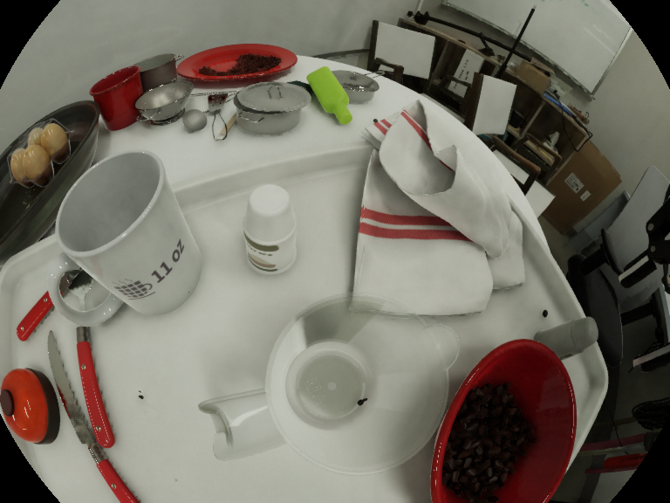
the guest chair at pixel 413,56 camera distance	1189 mm
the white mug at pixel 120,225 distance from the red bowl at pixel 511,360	330 mm
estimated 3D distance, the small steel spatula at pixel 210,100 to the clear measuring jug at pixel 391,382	433 mm
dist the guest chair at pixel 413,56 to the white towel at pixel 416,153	1473 mm
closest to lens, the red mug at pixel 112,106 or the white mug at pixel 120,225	the white mug
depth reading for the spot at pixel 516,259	254 mm
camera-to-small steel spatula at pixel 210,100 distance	322 mm
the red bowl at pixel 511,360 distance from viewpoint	155 mm
